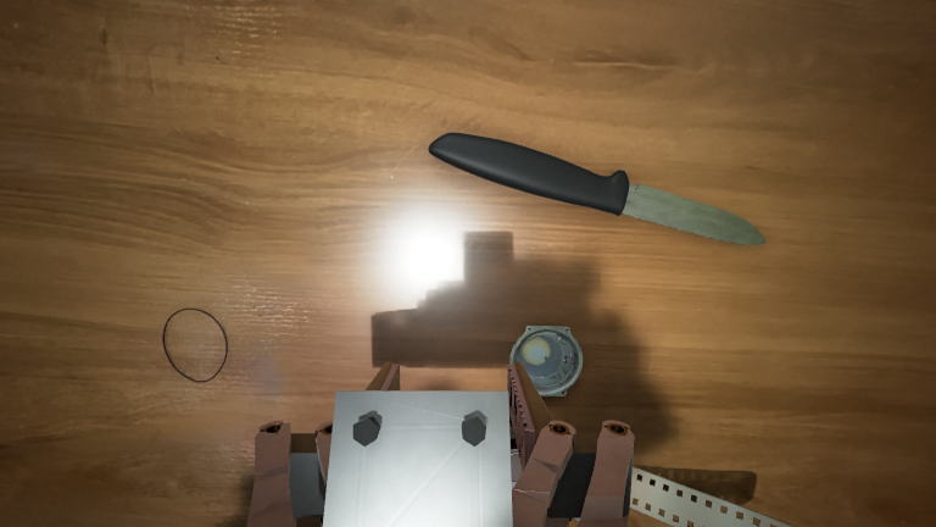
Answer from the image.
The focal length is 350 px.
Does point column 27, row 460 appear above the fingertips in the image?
no
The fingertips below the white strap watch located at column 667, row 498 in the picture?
no
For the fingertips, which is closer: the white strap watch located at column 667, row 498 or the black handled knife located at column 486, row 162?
black handled knife
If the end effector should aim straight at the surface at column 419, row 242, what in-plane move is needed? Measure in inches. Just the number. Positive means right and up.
[-0.8, +2.7]
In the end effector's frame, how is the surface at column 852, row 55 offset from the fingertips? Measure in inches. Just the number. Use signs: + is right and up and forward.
[+8.7, +6.7, +1.5]
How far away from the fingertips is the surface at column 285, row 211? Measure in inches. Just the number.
5.3
